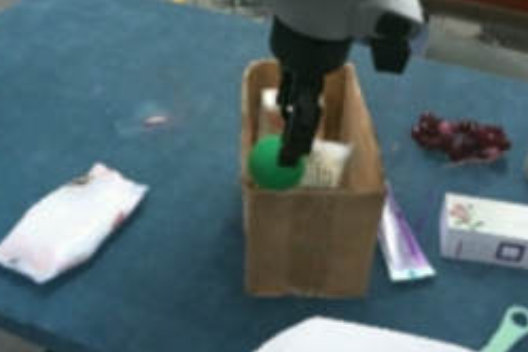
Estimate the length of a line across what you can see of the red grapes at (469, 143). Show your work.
Actual size: about 13.1 cm
Endpoints: (411, 131), (504, 151)
Size in the image = sqrt((504 - 411)^2 + (151 - 131)^2) = 95 px
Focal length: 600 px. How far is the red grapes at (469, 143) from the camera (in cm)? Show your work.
Depth = focal length * actual size / size in the image = 600 * 13.1 / 95 = 82.7 cm
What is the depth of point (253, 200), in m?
0.553
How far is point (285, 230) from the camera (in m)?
0.578
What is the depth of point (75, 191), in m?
0.714
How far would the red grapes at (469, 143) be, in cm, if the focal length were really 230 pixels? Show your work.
Depth = focal length * actual size / size in the image = 230 * 13.1 / 95 = 31.7 cm
